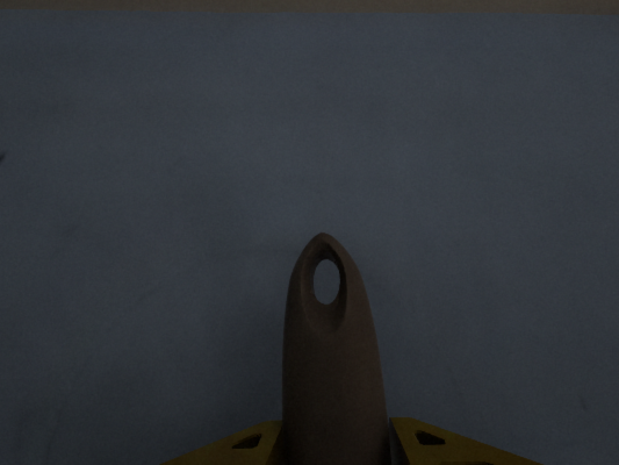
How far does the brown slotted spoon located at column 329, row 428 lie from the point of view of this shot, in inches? approx. 2.9 inches
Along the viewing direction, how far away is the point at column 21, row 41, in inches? approx. 7.8 inches
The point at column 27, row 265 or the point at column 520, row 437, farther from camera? the point at column 27, row 265
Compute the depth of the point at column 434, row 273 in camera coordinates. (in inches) approx. 5.8 inches
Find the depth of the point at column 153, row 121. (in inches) approx. 7.0 inches
